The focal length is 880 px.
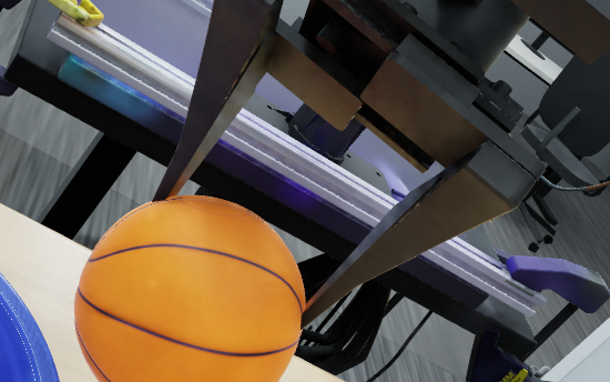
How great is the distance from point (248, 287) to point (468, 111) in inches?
3.89

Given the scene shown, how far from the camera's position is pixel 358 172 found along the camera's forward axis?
87.8cm

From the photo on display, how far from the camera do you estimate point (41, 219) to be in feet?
5.26

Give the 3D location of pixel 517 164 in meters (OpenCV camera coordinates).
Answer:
(0.066, -0.008, 0.272)

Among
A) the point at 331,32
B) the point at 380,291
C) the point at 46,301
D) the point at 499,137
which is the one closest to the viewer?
the point at 499,137

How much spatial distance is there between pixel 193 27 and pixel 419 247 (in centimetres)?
64.9

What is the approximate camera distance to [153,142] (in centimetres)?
74.3

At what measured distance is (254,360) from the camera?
314mm

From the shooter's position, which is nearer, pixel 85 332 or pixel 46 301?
pixel 85 332

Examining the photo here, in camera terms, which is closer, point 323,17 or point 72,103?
point 323,17

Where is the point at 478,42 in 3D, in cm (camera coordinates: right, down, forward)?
(6.1, -5.2, 30.7)

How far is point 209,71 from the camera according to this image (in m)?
0.31

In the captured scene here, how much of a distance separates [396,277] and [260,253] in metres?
0.54

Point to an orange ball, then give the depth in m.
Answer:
(165, 311), 0.304 m

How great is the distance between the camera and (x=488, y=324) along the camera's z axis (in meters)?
0.89

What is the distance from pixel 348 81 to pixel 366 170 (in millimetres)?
578

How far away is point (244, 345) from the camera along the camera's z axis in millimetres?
309

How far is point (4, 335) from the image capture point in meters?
0.38
